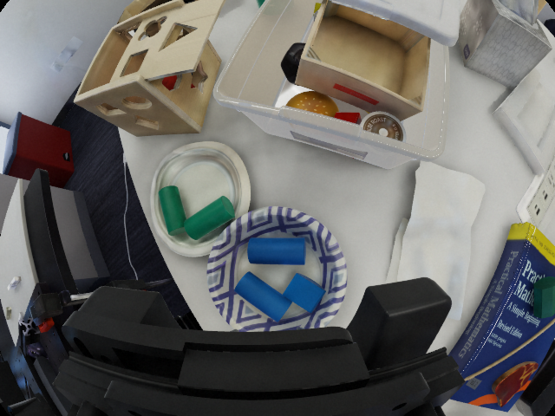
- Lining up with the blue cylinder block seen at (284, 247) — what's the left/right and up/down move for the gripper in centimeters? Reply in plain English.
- Pointing the fingers straight at the blue cylinder block seen at (284, 247) calls for a shift of 2.0 centimetres to the right and 1.1 centimetres up.
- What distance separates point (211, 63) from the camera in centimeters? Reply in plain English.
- The estimated depth of point (211, 63) from the camera is 29.5 centimetres.
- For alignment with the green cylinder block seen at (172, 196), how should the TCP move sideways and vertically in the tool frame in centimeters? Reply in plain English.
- The horizontal and vertical correction to target the green cylinder block seen at (172, 196) is 11.9 centimetres to the left and 4.9 centimetres up.
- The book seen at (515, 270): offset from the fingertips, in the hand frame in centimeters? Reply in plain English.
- Relative to the gripper's fingertips, the book seen at (515, 270) is positioned 29.1 centimetres to the right, 0.1 centimetres up and 1.0 centimetres forward.
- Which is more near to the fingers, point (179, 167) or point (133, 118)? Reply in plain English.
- In the comparison of point (179, 167) and point (133, 118), the gripper's nearest is point (179, 167).
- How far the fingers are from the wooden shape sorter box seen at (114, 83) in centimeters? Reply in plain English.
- Distance from the fingertips to the wooden shape sorter box seen at (114, 83): 27.7 centimetres.
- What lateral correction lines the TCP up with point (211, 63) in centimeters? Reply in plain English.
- The lateral shift required before the jaws line up with point (211, 63) is 7.9 centimetres to the left.
